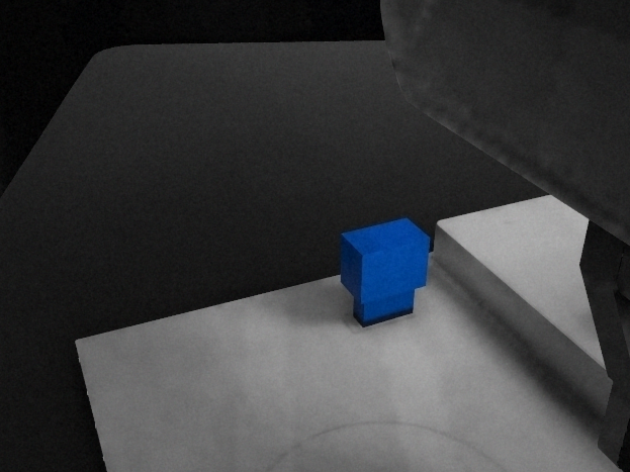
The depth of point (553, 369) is 19.1 cm.
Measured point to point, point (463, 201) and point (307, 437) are 14.2 cm apart.
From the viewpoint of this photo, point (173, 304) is 22.9 cm away.
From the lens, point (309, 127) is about 35.1 cm away.
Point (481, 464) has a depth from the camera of 16.6 cm.
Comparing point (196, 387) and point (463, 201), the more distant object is point (463, 201).
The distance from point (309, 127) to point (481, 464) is 21.5 cm.
